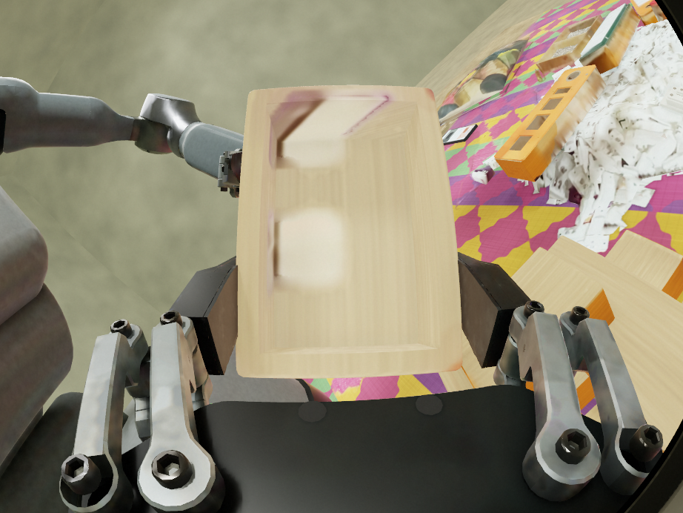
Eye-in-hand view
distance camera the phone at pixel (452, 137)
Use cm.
Looks like 91.6 cm.
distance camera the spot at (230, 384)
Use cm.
Looks like 30.7 cm.
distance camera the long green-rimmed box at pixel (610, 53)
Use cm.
Looks like 35.6 cm.
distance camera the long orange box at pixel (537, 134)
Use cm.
Looks like 40.3 cm.
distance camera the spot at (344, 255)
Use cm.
Looks like 14.1 cm.
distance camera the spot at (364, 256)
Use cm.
Looks like 14.1 cm.
